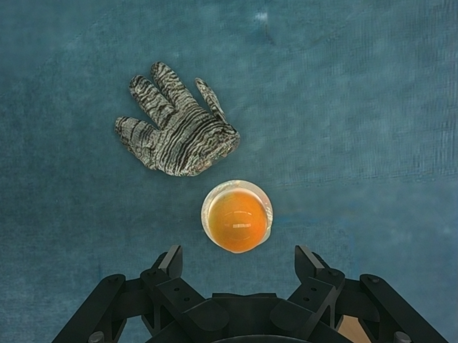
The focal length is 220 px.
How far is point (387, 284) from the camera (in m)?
0.112
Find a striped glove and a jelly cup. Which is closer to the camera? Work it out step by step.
Striped glove: pixel (187, 134), depth ≈ 25.2 cm
Jelly cup: pixel (235, 211), depth ≈ 22.8 cm
Depths: 22.8 < 25.2
Closer: jelly cup
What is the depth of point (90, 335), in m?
0.080
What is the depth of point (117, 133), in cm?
27.2
